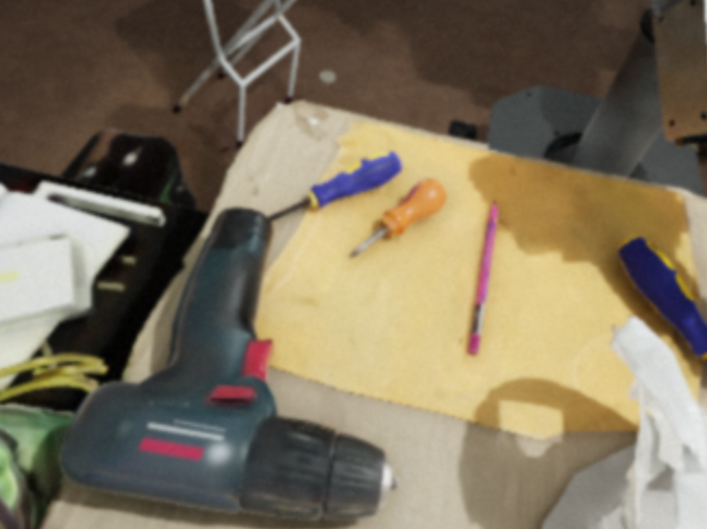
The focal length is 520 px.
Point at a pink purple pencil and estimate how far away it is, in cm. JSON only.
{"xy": [492, 231], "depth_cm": 43.8}
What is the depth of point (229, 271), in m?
0.349
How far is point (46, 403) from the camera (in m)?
0.460
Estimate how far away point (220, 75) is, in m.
1.729
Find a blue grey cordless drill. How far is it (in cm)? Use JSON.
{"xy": [207, 392], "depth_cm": 30.4}
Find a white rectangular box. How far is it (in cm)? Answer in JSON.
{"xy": [3, 290], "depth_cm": 47.2}
